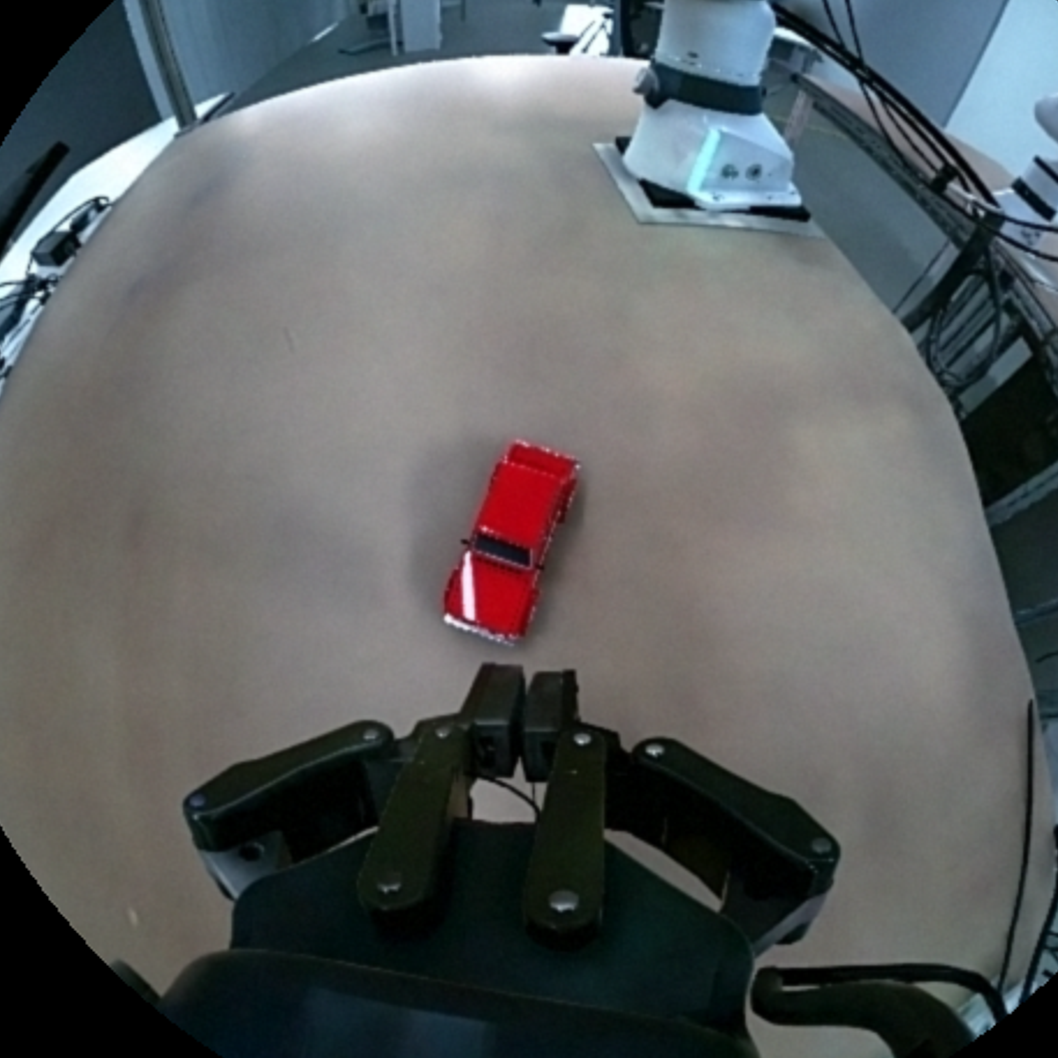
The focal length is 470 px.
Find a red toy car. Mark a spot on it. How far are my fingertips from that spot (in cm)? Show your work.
Where the fingertips would meet: pixel (528, 692), depth ≈ 16.1 cm
Red toy car: pixel (501, 577), depth ≈ 23.1 cm
Ahead = object depth − fingertip depth = 23.1 − 16.1 = 7.0 cm
Right of the fingertips ≈ -2.2 cm
Down from the fingertips ≈ -3.0 cm
Distance = √(ahead² + right² + down²) = √(7.0² + (-2.2)² + (-3.0)²) = 7.9 cm
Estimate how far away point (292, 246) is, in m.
0.372
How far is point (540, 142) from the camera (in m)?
0.488
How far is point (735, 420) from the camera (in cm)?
32.2
